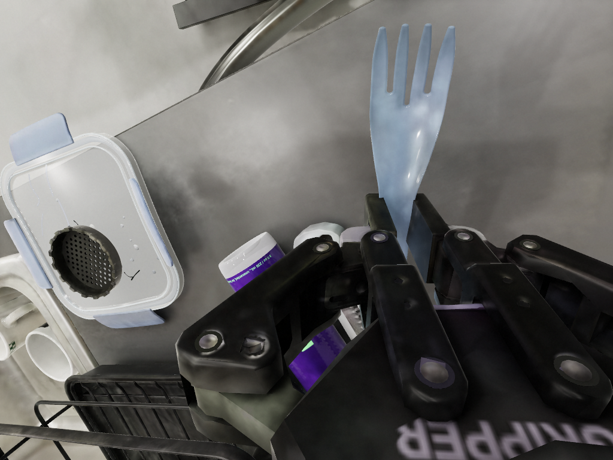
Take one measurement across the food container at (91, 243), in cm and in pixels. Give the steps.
Actual size ≈ 20.6 cm
Opposite edges: (39, 121), (127, 327)
Size in pixels = √((127 - 39)² + (327 - 121)²) = 224 px
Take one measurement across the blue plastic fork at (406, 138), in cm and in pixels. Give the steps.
Actual size ≈ 2.4 cm
Opposite edges: (370, 133), (435, 143)
Size in pixels = √((435 - 370)² + (143 - 133)²) = 66 px
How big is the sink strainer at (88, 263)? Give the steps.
Actual size ≈ 7.3 cm
Opposite edges: (56, 231), (113, 288)
Size in pixels = √((113 - 56)² + (288 - 231)²) = 81 px
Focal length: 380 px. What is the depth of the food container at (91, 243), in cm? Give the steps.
Depth = focal length × actual size / size in pixels = 380 × 20.6 / 224 = 34.9 cm
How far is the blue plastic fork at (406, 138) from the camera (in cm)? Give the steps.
Depth = focal length × actual size / size in pixels = 380 × 2.4 / 66 = 13.8 cm
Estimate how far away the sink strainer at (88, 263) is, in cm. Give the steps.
Depth = focal length × actual size / size in pixels = 380 × 7.3 / 81 = 34.2 cm
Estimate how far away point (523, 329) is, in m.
0.079
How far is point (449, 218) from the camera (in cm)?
25.5
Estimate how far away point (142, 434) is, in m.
0.459
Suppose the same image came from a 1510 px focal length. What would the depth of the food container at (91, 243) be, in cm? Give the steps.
Depth = focal length × actual size / size in pixels = 1510 × 20.6 / 224 = 138.9 cm
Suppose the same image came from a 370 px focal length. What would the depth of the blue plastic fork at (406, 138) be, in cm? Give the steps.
Depth = focal length × actual size / size in pixels = 370 × 2.4 / 66 = 13.5 cm
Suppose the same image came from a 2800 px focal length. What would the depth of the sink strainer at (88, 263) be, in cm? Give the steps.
Depth = focal length × actual size / size in pixels = 2800 × 7.3 / 81 = 252.3 cm
